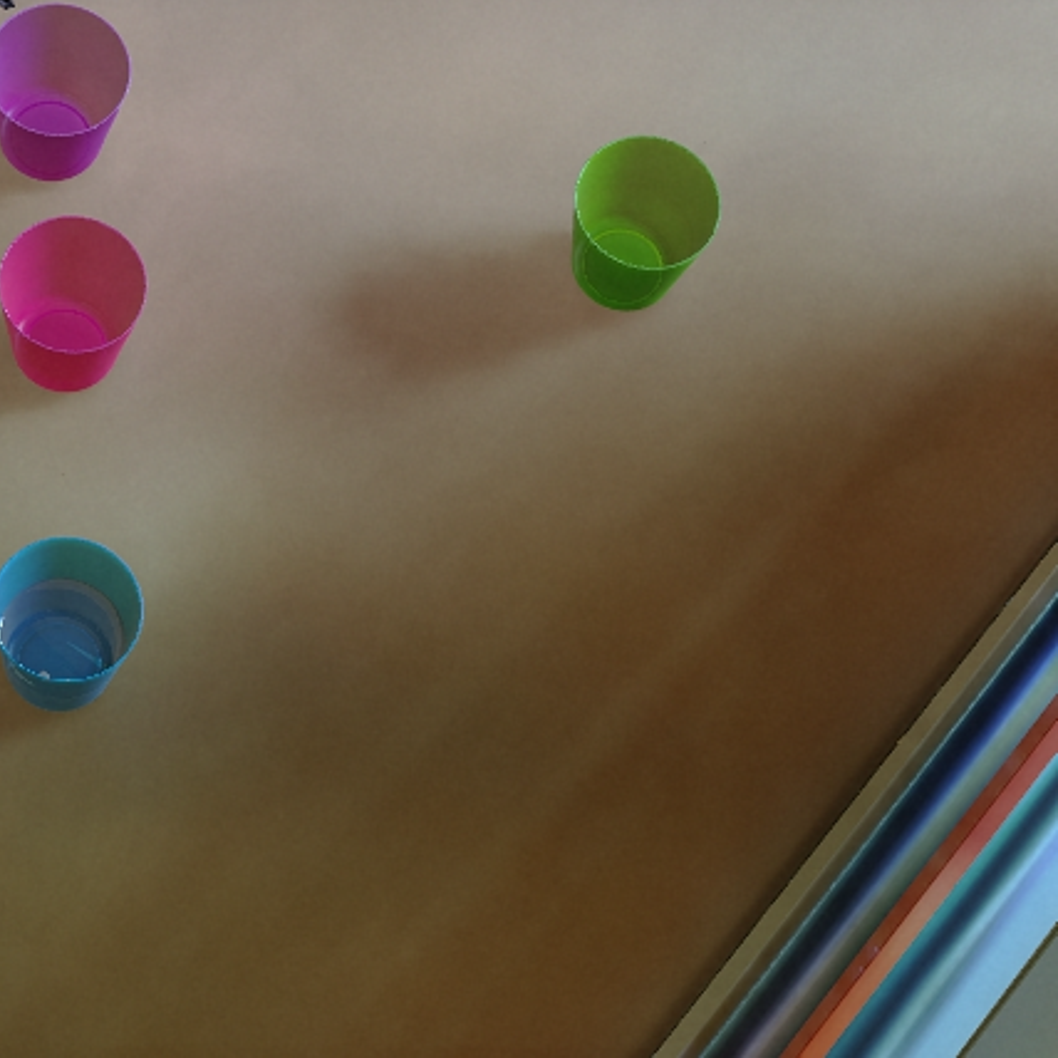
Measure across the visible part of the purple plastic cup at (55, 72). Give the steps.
Actual size ≈ 9.4 cm
Endpoints: (13, 165), (84, 10)
Size in the image = √((84 − 13)² + (165 − 10)²) = 170 px
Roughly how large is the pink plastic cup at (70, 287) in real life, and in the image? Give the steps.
Actual size ≈ 9.5 cm
Endpoints: (26, 376), (102, 223)
Size in the image = √((102 − 26)² + (376 − 223)²) = 171 px
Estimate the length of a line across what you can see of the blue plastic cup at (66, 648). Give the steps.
Actual size ≈ 9.3 cm
Endpoints: (66, 537), (66, 710)
Size in the image = 710 − 537 = 173 px
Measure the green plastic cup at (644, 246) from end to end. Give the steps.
Actual size ≈ 9.6 cm
Endpoints: (641, 309), (651, 136)
Size in the image = √((651 − 641)² + (309 − 136)²) = 173 px
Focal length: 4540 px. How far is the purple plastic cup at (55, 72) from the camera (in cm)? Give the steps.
Depth = focal length × actual size / size in the image = 4540 × 9.4 / 170 = 251.0 cm
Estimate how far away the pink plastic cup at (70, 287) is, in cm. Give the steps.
Depth = focal length × actual size / size in the image = 4540 × 9.5 / 171 = 252.2 cm
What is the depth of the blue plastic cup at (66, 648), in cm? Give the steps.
Depth = focal length × actual size / size in the image = 4540 × 9.3 / 173 = 244.1 cm
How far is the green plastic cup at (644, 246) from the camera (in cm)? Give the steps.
Depth = focal length × actual size / size in the image = 4540 × 9.6 / 173 = 251.9 cm
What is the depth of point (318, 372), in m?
2.43
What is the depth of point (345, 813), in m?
2.34
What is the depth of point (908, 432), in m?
2.44
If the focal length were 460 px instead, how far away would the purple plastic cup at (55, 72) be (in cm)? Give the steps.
Depth = focal length × actual size / size in the image = 460 × 9.4 / 170 = 25.4 cm
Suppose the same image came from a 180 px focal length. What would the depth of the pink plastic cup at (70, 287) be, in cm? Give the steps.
Depth = focal length × actual size / size in the image = 180 × 9.5 / 171 = 10.0 cm
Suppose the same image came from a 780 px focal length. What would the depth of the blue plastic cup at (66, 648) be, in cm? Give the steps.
Depth = focal length × actual size / size in the image = 780 × 9.3 / 173 = 41.9 cm
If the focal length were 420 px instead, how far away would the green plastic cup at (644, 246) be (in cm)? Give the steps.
Depth = focal length × actual size / size in the image = 420 × 9.6 / 173 = 23.3 cm
